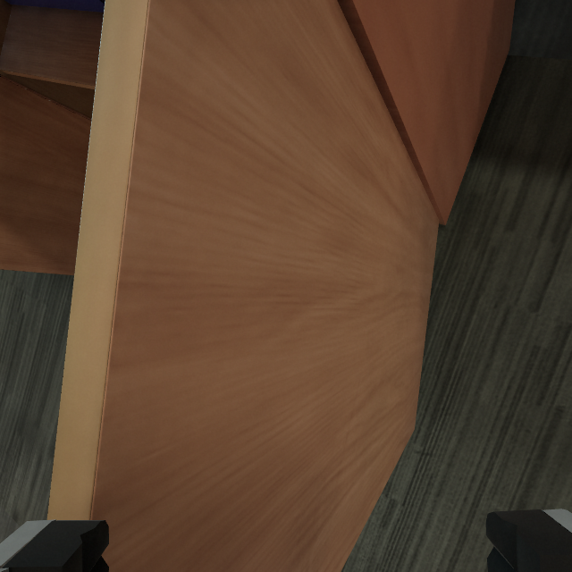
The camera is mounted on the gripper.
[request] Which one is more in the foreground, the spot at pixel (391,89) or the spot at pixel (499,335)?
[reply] The spot at pixel (391,89) is closer.
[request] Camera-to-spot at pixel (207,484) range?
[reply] 16.8 centimeters.
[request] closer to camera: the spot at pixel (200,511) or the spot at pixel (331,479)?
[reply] That's the spot at pixel (200,511).
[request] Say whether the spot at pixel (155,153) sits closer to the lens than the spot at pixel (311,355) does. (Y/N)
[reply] Y
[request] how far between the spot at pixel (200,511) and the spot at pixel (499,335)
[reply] I'd say 82.4 centimeters.
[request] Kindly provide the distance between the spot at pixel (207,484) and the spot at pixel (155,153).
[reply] Straight line: 13.1 centimeters.
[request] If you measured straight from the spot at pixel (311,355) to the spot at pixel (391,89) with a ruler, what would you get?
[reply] It comes to 23.5 centimeters.
